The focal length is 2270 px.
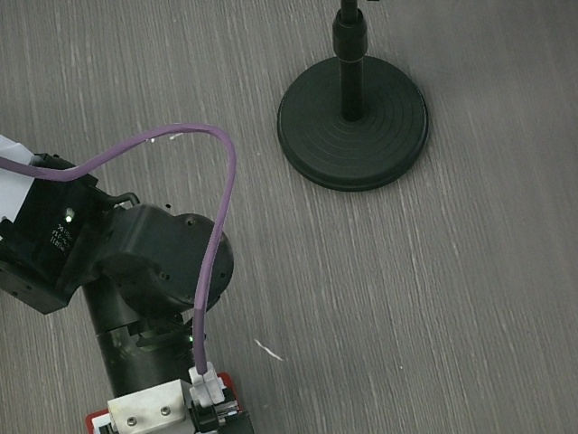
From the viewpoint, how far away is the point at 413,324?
159.8cm

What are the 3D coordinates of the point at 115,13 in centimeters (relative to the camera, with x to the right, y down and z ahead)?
(-13.2, -15.5, 172.5)

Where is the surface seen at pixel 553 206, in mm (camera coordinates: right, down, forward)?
(191, -7, 1636)

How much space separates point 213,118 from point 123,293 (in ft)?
1.001

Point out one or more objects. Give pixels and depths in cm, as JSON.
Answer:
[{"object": "black stand", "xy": [356, 98], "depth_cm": 162.0}]

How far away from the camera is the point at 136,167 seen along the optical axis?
1.664m

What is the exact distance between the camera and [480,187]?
1645 millimetres

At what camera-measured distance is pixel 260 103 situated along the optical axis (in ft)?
5.526

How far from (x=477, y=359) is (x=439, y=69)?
0.775 ft

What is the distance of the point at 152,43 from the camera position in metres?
1.712

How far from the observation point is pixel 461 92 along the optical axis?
1.682 m

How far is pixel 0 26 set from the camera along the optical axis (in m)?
1.724

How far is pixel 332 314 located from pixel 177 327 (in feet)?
0.695

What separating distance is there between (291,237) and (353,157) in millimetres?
73

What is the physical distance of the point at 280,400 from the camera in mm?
1576

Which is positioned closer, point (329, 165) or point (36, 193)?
point (36, 193)

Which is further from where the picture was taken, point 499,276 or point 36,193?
point 499,276

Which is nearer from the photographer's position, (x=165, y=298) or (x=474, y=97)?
(x=165, y=298)
